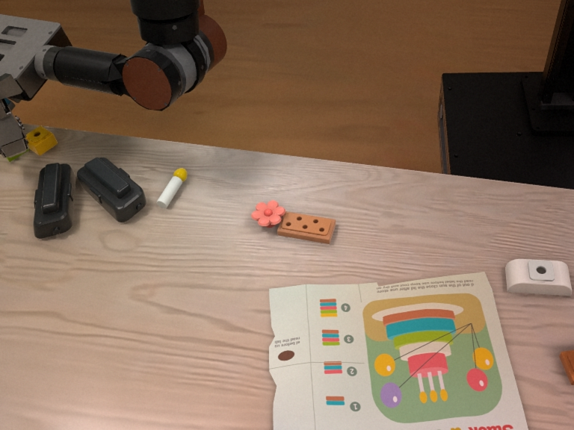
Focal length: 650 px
For this image, determine the depth of the yellow brick at (39, 140). (Unit: centimeters) Number only.
Answer:
90.0
For this image, determine the depth of the white candle at (174, 181). (Unit: centimeters) Number only.
Answer:
82.8
For this image, determine the depth of the flat rectangular block at (312, 226). (Unit: centimeters) Number only.
Answer:
76.0
For this image, determine the depth of the white curved brick at (541, 275). (Unit: centimeters) Number only.
Answer:
67.4
